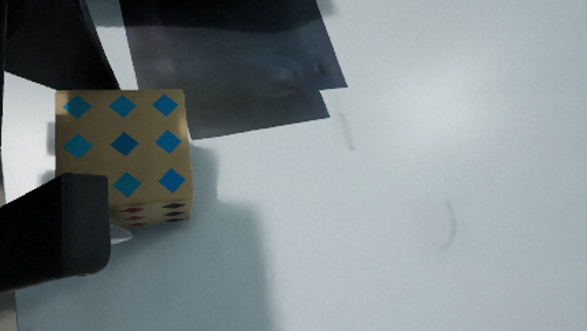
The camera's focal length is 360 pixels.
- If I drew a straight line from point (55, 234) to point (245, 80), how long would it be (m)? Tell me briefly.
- Measured point to point, point (55, 234) and point (245, 80) are 0.207 m apart.
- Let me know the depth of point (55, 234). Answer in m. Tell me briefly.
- Point (55, 234) appears at a camera distance of 0.067 m.
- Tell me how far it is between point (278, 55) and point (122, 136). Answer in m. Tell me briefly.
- Between point (278, 55) and point (122, 136), the distance is 0.150 m.
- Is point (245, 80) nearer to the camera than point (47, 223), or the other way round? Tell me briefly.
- Measured from the camera, the closer of point (47, 223) and point (245, 80) is point (47, 223).
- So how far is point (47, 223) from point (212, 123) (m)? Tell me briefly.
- Straight-line distance, point (47, 223) to point (212, 123): 0.176 m.
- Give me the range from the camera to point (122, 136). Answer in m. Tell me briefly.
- In this image, the depth of point (122, 136) is roughly 0.163 m.
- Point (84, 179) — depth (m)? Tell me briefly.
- Point (84, 179) appears at a camera distance of 0.073 m.
